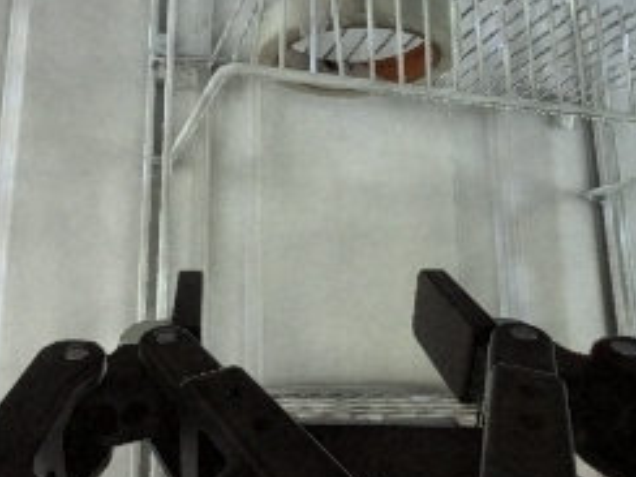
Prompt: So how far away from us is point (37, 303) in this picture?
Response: Approx. 0.281 m

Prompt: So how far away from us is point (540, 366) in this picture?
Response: Approx. 0.121 m

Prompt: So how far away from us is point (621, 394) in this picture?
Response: Approx. 0.127 m

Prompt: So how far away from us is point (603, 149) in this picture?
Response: Approx. 0.438 m

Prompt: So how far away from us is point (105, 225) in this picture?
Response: Approx. 0.303 m

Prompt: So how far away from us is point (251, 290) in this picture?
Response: Approx. 0.335 m

